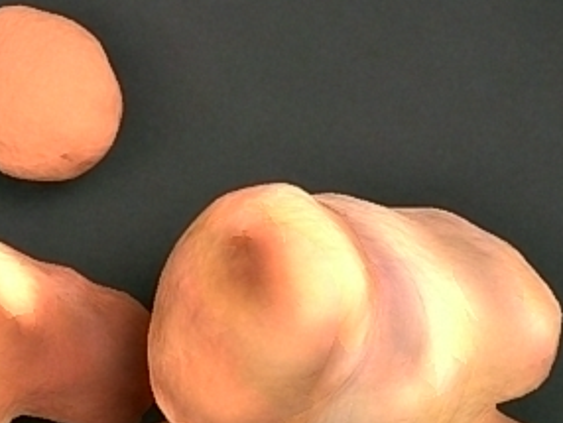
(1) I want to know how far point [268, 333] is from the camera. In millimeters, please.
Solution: It's about 106 mm away.
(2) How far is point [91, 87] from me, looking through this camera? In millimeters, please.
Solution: Around 146 mm.
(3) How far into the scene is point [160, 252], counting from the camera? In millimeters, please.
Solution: 161 mm.
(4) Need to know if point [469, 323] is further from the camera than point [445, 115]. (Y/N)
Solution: N
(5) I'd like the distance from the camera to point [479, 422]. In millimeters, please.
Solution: It's 135 mm away.
